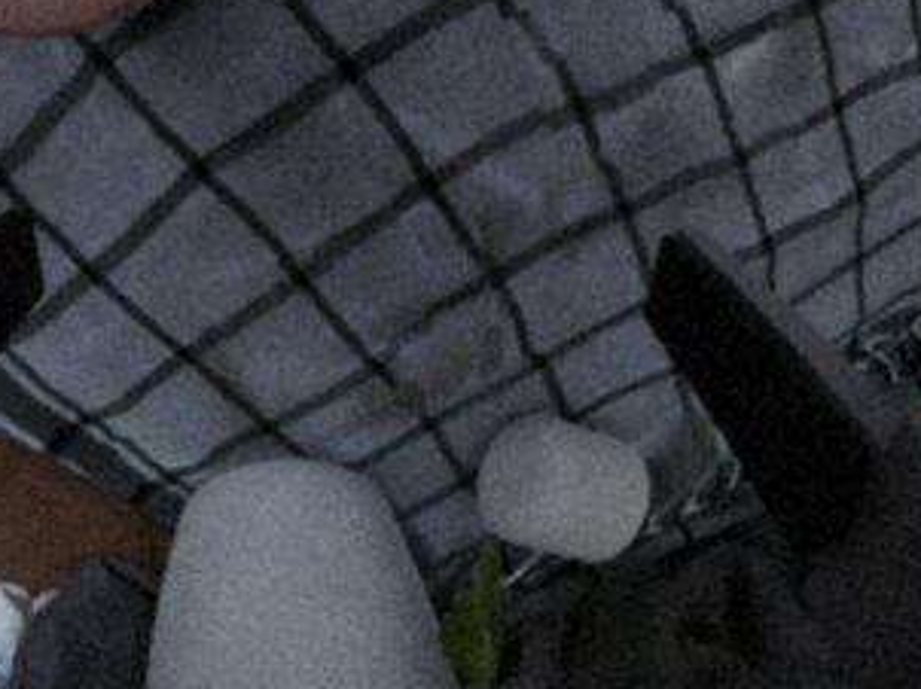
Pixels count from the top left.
Query: How far is the small white cup @ (x=602, y=513) to the white plant pot @ (x=321, y=626) (millimetres)?
Result: about 140 millimetres
Query: Looking at the picture, what's the actual width of the small white cup @ (x=602, y=513) (millimetres)?
Result: about 60 millimetres
